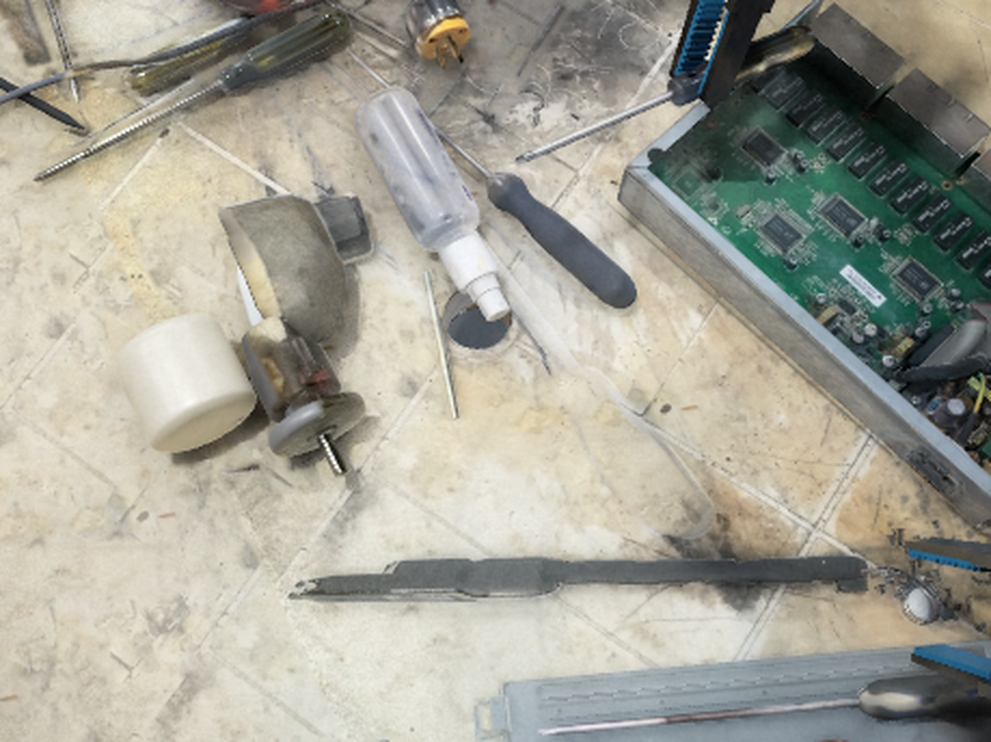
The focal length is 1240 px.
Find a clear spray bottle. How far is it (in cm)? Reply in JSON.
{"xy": [435, 203], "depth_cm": 73.0}
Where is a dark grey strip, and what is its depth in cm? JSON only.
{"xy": [439, 579], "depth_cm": 69.0}
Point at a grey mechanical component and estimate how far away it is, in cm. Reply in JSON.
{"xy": [296, 292], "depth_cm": 70.6}
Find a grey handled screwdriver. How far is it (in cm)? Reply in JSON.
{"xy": [586, 259], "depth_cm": 73.8}
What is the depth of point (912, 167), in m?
0.76
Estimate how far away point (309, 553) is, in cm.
70.7
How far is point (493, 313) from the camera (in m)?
0.72
